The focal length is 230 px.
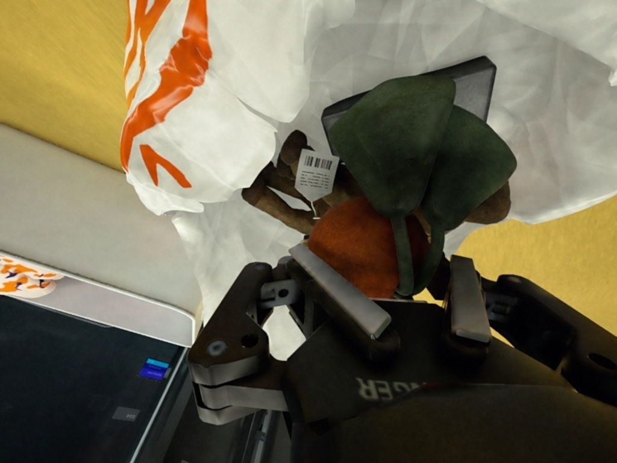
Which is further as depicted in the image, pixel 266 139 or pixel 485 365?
pixel 266 139

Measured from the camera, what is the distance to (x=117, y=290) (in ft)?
0.86

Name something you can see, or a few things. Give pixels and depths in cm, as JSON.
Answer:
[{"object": "plush toy", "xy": [400, 149], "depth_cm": 12.1}]

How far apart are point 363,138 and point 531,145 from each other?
0.16 meters

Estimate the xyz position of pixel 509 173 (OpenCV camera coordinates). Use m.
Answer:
(0.121, -0.035, 0.139)

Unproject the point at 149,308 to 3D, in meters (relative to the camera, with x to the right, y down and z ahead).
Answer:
(-0.347, 0.169, 0.502)

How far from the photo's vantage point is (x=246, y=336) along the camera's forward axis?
74mm

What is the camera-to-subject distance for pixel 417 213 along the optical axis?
0.19 metres

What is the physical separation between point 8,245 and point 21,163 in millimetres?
126

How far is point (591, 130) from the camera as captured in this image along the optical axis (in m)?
0.12

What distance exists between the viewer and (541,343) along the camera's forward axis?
0.306 ft

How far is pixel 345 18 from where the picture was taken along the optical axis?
89mm

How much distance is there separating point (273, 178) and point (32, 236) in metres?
0.28

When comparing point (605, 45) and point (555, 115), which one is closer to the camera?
point (605, 45)

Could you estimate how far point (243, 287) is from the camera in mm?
97

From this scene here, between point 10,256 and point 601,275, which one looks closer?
point 10,256

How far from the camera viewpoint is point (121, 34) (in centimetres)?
21.1

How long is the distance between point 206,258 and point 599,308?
24.01 inches
